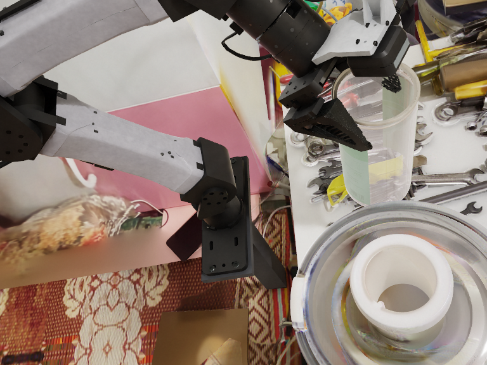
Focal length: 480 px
How wide is the white hollow cylinder @ column 391, row 253, for grasping purposes? No need to be exact.
Answer: 7 cm
Find the distance between the metal wrench @ column 451, row 178 and the white hollow cylinder @ column 391, row 253. No need to be exact.
Answer: 35 cm
Nearer to camera: the flattened carton @ column 179, row 339, or the open end wrench @ column 332, row 170?
Answer: The open end wrench
